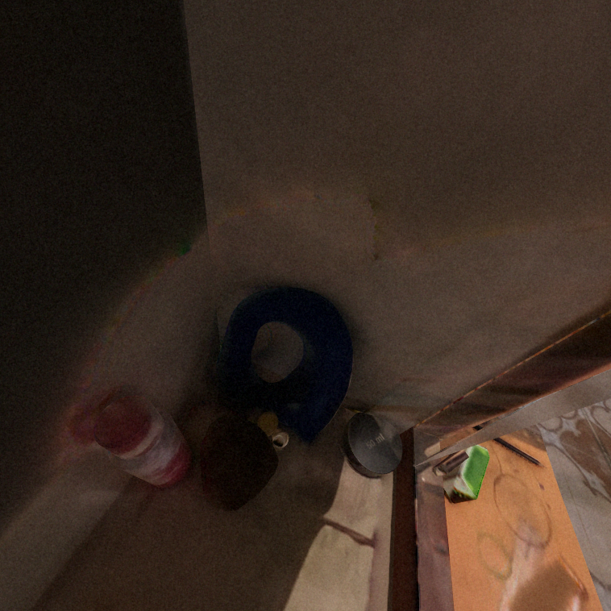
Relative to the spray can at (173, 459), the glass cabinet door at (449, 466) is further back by 59 mm.
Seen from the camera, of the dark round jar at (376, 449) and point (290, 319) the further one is the dark round jar at (376, 449).
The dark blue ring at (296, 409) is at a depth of 290 mm.
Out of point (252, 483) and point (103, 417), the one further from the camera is point (252, 483).
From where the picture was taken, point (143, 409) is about 155 mm away.
